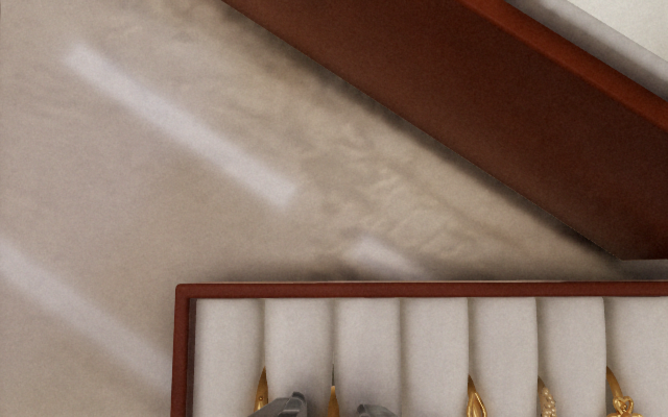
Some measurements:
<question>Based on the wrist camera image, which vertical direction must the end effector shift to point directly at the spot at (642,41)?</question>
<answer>up</answer>
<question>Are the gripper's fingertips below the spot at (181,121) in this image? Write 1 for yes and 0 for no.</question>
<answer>1</answer>
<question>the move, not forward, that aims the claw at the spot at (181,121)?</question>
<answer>left 4.0 cm, then up 3.5 cm</answer>
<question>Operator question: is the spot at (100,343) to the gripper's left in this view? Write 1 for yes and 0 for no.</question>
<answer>1</answer>
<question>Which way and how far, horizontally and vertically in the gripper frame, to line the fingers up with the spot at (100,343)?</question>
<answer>left 5.8 cm, then down 1.3 cm</answer>
